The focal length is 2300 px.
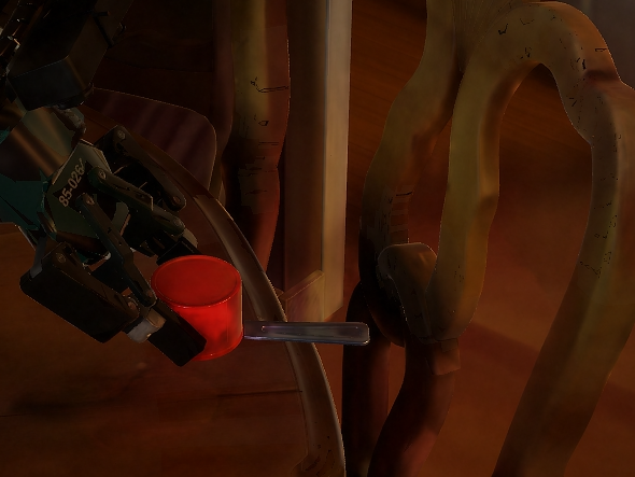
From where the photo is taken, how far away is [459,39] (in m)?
1.43

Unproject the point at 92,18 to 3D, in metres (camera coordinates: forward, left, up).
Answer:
(1.156, 0.113, 0.110)

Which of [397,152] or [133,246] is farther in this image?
[397,152]

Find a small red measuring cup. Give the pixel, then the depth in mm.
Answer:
(202,297), 1234 mm

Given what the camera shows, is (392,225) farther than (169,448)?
Yes

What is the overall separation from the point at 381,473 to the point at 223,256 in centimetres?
22.7

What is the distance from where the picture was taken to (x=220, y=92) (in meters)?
2.13

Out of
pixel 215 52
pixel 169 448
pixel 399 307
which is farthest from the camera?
pixel 215 52

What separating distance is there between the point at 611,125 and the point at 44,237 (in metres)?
0.31

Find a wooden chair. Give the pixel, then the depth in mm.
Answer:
[494,48], 1391 mm

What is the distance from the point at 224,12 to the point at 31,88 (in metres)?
0.98

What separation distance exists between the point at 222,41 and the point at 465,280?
2.370 ft

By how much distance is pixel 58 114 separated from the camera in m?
1.20

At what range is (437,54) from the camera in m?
1.45

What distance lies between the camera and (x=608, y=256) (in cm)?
124.2

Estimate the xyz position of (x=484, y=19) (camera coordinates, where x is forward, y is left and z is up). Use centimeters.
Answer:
(140.1, -10.2, 13.3)

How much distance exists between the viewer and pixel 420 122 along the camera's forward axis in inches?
57.75

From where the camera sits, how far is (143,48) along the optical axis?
2.14 metres

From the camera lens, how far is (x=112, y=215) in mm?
1234
